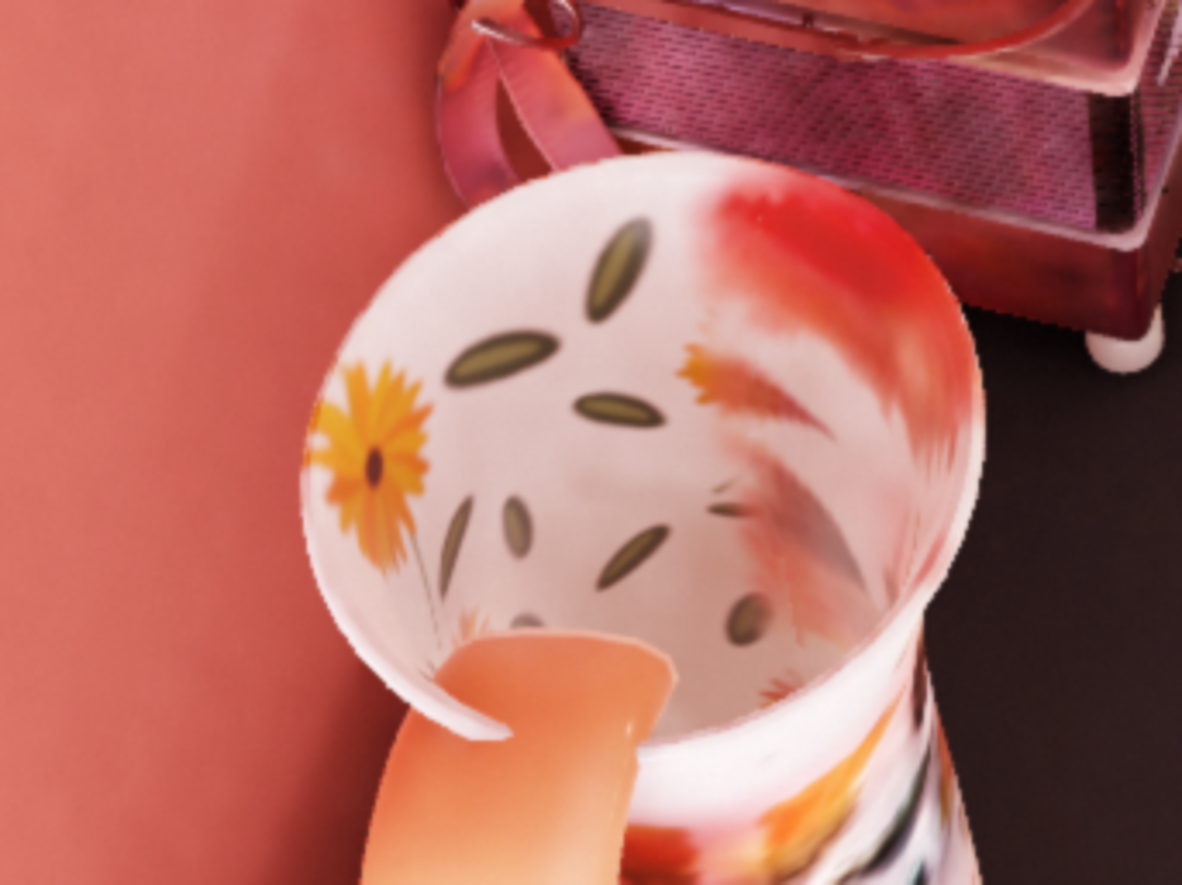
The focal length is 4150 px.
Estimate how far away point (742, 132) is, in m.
1.098
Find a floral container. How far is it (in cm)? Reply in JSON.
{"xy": [746, 387], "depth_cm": 82.1}
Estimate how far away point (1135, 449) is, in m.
1.128
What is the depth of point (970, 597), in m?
1.106
